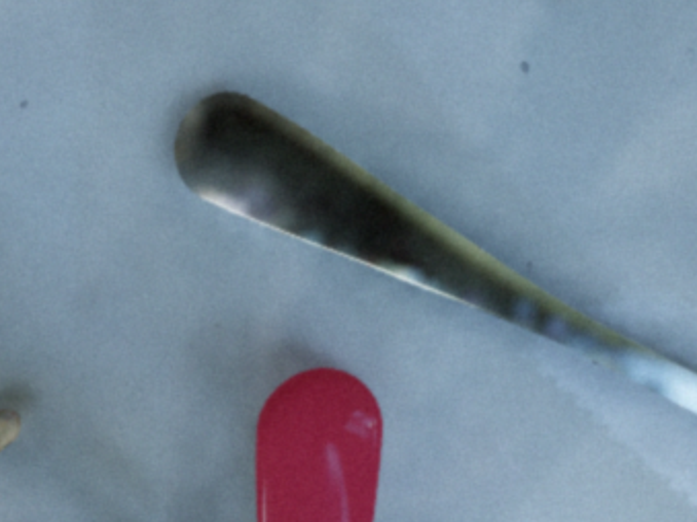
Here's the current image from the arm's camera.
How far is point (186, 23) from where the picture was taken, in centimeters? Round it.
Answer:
About 8 cm.
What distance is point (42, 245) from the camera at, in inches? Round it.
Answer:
About 3 in.
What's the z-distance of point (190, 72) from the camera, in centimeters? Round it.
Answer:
About 8 cm.
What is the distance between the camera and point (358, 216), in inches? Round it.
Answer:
About 3 in.
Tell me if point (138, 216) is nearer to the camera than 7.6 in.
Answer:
Yep.
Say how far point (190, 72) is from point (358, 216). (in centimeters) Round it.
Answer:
About 4 cm.
